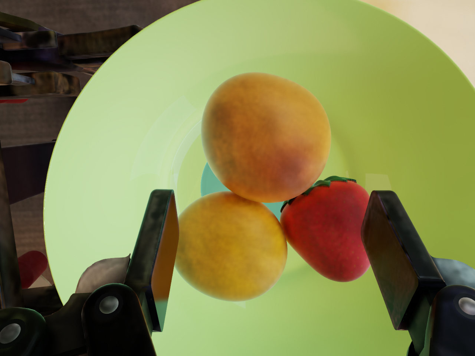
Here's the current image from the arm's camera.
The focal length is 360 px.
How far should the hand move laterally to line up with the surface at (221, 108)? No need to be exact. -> Left 2 centimetres
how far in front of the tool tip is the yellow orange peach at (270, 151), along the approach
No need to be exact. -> 2 centimetres
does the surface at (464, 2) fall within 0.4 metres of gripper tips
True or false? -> True
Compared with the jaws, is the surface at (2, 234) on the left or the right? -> Left
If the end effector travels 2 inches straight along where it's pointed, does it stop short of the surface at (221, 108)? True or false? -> False
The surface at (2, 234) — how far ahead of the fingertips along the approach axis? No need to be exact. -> 8 centimetres
